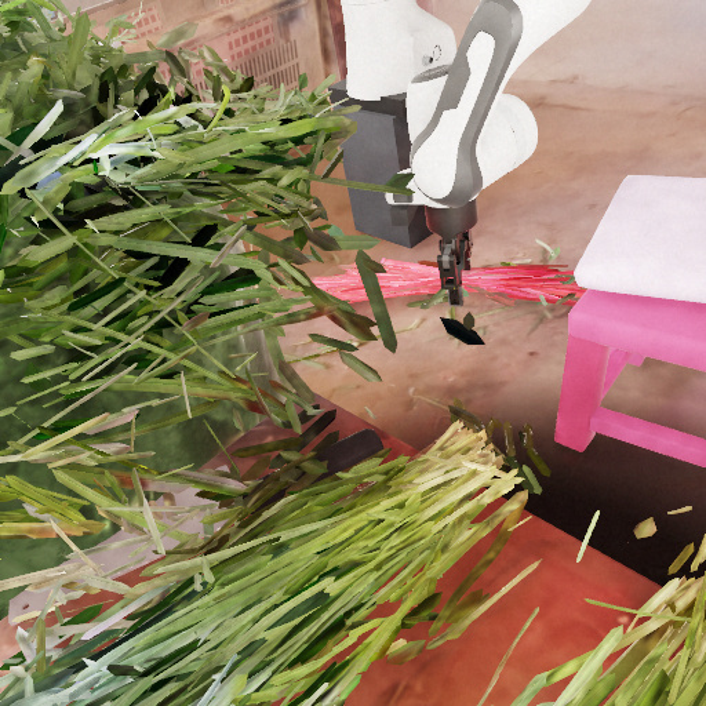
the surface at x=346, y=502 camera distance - 0.565 m
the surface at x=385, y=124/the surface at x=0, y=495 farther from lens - The surface at x=385, y=124
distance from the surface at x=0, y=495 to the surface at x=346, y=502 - 0.235 m
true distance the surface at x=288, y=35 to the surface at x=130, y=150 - 1.289 m
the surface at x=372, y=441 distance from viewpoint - 0.587 m
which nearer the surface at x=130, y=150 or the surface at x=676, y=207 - The surface at x=130, y=150
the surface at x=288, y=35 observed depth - 1.635 m
